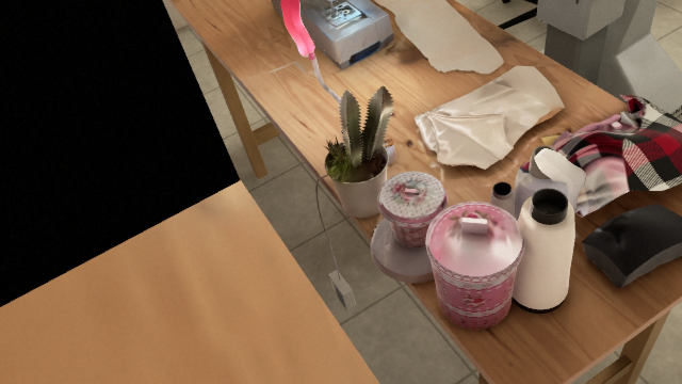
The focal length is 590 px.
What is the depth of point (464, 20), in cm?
151.3
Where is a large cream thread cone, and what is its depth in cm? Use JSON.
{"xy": [545, 216], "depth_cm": 80.1}
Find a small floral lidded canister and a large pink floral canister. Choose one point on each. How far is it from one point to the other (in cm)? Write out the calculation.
Small floral lidded canister: pixel (400, 204), depth ≈ 97.9 cm
Large pink floral canister: pixel (484, 246), depth ≈ 82.9 cm
Gap in the image plane ≈ 11.8 cm
Depth gap = 97.9 - 82.9 = 15.0 cm
Total distance = sqrt(gap in the image plane^2 + depth gap^2) = sqrt(11.8^2 + 15.0^2) = 19.1 cm
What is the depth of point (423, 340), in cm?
178.3
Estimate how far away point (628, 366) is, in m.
1.433
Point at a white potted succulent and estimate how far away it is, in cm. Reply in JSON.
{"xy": [360, 177], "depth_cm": 106.2}
